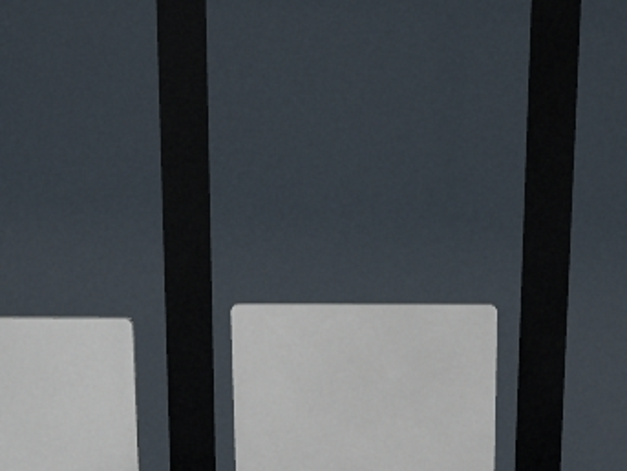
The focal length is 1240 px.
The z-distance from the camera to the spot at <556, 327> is 16.1 centimeters.
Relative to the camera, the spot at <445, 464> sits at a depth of 16.1 centimeters.
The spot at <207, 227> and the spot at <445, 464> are 4.4 centimeters apart.
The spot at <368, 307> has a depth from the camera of 15.8 centimeters.
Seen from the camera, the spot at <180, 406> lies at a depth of 16.7 centimeters.
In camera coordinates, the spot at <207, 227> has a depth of 16.2 centimeters.
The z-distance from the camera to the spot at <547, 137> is 15.7 centimeters.
